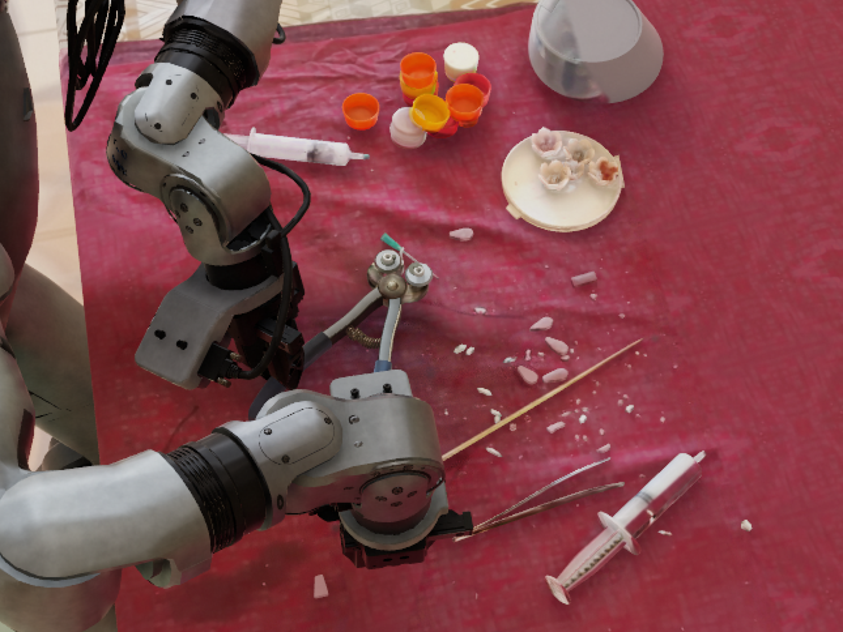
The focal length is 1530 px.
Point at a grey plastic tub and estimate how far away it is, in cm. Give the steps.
Location: (607, 28)
Edge pixels: (530, 30), (662, 56)
Apparent span = √((662 - 530)² + (56 - 30)²) = 135 px
True span ≈ 11.6 cm
Depth = focal length · true span / apparent span = 1530 · 11.6 / 135 = 131.5 cm
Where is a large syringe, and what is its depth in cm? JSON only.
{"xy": [614, 532], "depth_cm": 104.1}
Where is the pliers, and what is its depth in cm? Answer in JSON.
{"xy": [388, 295], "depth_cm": 113.2}
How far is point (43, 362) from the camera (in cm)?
130.5
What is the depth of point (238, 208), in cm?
94.6
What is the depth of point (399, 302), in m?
1.131
